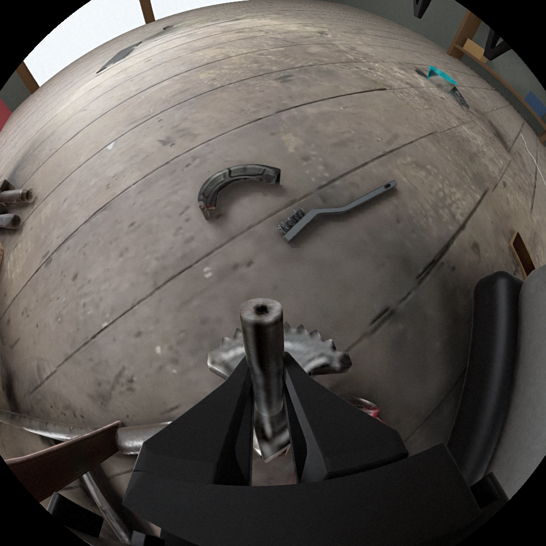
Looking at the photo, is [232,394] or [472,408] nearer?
[232,394]

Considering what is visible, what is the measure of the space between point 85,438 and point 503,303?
460 millimetres

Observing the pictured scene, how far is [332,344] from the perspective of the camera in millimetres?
144

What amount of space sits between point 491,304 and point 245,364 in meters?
0.268

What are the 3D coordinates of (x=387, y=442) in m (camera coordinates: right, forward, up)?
(0.024, 0.034, -0.036)

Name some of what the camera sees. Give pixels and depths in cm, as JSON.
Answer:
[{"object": "curved metal shoe", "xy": [239, 171], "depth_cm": 26.7}, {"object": "turquoise bowl", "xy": [442, 82], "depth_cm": 44.0}, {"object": "grey wire brush", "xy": [299, 216], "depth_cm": 26.0}]

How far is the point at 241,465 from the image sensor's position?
68 millimetres

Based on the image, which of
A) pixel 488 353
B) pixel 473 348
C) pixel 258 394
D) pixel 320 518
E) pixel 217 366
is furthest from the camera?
pixel 473 348

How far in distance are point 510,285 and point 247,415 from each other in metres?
0.287

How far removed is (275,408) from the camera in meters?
0.097

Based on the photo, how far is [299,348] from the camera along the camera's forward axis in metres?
0.141

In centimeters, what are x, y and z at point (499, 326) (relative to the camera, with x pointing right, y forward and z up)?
(24.2, 14.9, -5.7)

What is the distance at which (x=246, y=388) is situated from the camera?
75mm

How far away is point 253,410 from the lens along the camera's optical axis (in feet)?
0.302

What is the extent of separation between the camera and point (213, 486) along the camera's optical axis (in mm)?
28

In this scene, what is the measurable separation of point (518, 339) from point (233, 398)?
0.922 ft

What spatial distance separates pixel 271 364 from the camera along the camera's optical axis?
0.273ft
